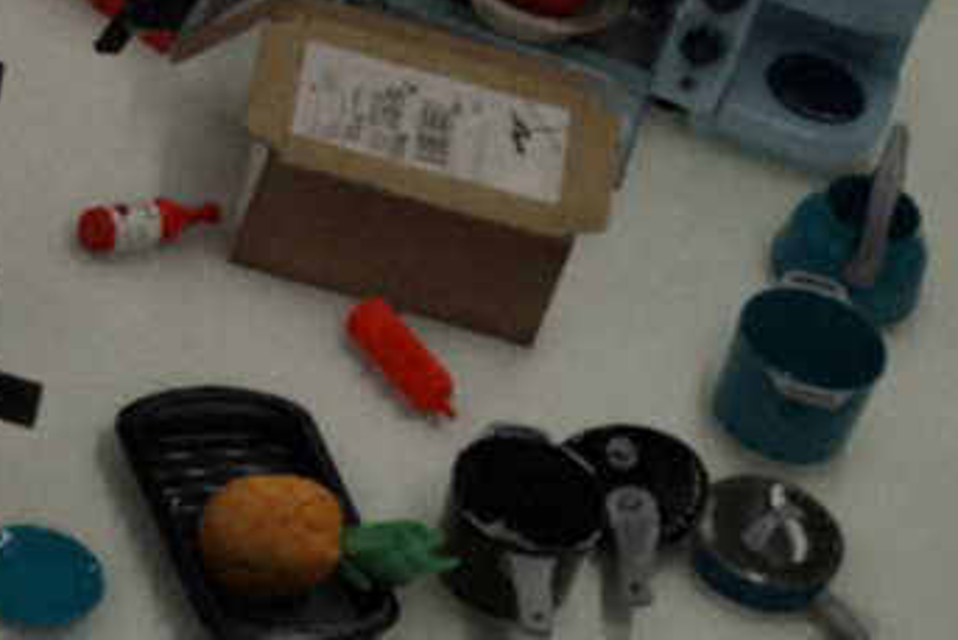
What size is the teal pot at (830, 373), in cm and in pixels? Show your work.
Real span: about 11.0 cm
Edges: (731, 338), (868, 403)
Span in pixels = sqrt((868 - 731)^2 + (403 - 338)^2) = 152 px
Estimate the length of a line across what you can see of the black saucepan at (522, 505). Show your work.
Real span: about 13.5 cm
Edges: (472, 609), (554, 442)
Span in pixels = sqrt((554 - 472)^2 + (609 - 442)^2) = 186 px
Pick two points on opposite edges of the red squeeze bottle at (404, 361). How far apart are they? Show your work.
Real span: about 11.3 cm
Edges: (356, 307), (455, 418)
Span in pixels = sqrt((455 - 356)^2 + (418 - 307)^2) = 149 px
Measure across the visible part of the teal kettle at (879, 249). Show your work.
Real span: about 11.5 cm
Edges: (827, 185), (920, 301)
Span in pixels = sqrt((920 - 827)^2 + (301 - 185)^2) = 149 px
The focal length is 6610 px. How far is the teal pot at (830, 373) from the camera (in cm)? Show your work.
Depth = focal length * real span / span in pixels = 6610 * 11.0 / 152 = 478.4 cm
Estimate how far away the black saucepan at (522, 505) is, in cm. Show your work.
Depth = focal length * real span / span in pixels = 6610 * 13.5 / 186 = 479.8 cm
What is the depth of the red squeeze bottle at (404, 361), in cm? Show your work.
Depth = focal length * real span / span in pixels = 6610 * 11.3 / 149 = 501.3 cm
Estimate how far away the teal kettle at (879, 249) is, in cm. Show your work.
Depth = focal length * real span / span in pixels = 6610 * 11.5 / 149 = 510.2 cm
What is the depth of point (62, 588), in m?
4.551
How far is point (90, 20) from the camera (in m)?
5.039
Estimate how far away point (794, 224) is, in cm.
499.9
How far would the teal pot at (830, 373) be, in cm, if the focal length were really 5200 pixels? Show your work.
Depth = focal length * real span / span in pixels = 5200 * 11.0 / 152 = 376.3 cm
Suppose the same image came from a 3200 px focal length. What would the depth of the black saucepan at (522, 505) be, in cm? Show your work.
Depth = focal length * real span / span in pixels = 3200 * 13.5 / 186 = 232.3 cm
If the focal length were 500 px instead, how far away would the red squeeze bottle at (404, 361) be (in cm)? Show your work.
Depth = focal length * real span / span in pixels = 500 * 11.3 / 149 = 37.9 cm
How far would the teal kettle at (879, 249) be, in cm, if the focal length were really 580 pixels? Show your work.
Depth = focal length * real span / span in pixels = 580 * 11.5 / 149 = 44.8 cm
